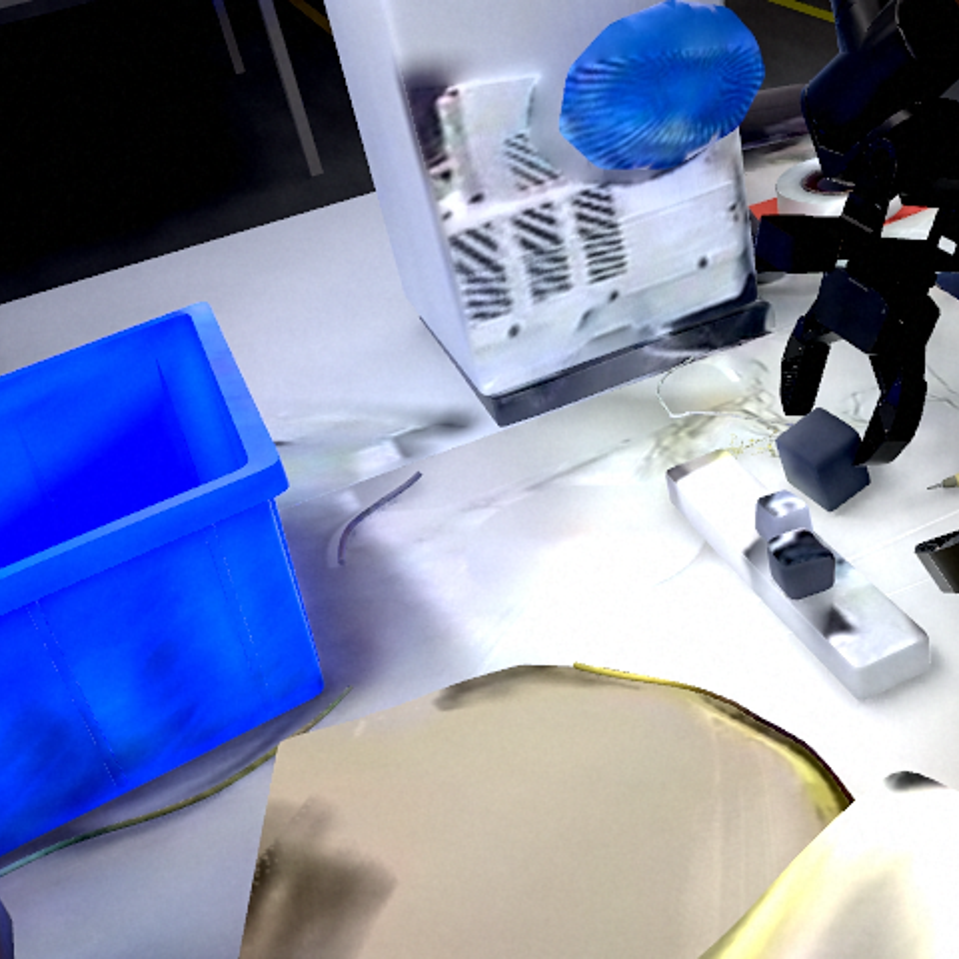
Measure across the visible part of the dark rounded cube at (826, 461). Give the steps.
Real span ~ 7.5 cm
Endpoints: (797, 421), (852, 497)
Apparent span = sqrt((852 - 797)**2 + (497 - 421)**2) = 94 px
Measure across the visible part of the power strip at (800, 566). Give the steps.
Real span ~ 6.5 cm
Endpoints: (763, 602), (827, 542)
Apparent span = sqrt((827 - 763)**2 + (602 - 542)**2) = 88 px
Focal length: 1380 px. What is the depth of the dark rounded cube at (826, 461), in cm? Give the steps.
Depth = focal length * real span / apparent span = 1380 * 7.5 / 94 = 110.1 cm
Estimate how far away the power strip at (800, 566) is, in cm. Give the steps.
Depth = focal length * real span / apparent span = 1380 * 6.5 / 88 = 101.9 cm
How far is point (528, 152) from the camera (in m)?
1.186
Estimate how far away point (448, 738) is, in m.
0.833
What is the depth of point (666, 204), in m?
1.263
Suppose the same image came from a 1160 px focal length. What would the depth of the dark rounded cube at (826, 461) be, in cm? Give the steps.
Depth = focal length * real span / apparent span = 1160 * 7.5 / 94 = 92.6 cm
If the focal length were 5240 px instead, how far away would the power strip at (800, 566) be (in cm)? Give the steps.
Depth = focal length * real span / apparent span = 5240 * 6.5 / 88 = 387.0 cm
